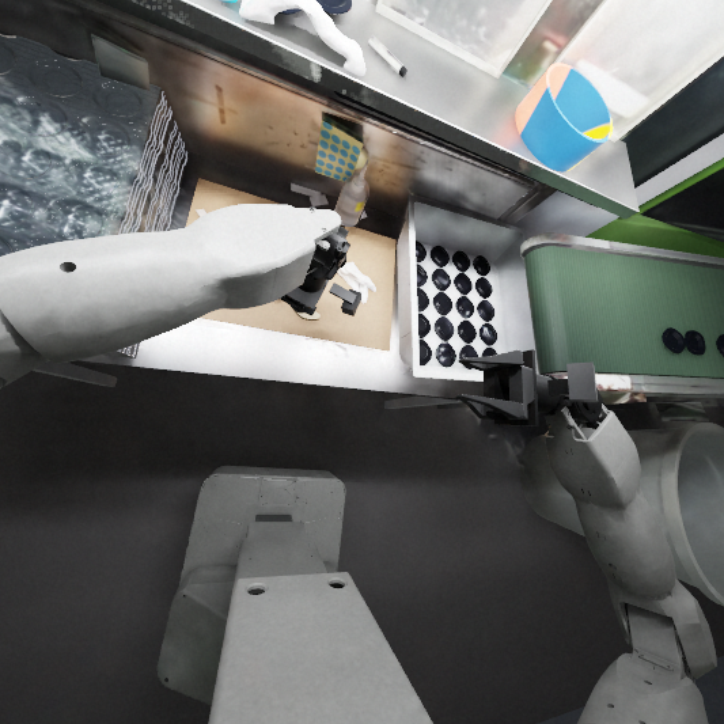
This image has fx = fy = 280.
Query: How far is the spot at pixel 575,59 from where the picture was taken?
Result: about 423 mm
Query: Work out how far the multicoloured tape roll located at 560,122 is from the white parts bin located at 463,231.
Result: about 398 mm
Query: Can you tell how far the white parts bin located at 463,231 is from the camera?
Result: about 792 mm
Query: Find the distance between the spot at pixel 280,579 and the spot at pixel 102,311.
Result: about 443 mm
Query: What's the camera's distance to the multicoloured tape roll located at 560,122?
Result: about 395 mm
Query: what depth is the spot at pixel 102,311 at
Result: about 251 mm
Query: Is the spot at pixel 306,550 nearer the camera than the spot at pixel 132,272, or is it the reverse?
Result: the spot at pixel 132,272
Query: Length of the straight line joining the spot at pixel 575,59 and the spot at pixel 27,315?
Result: about 770 mm
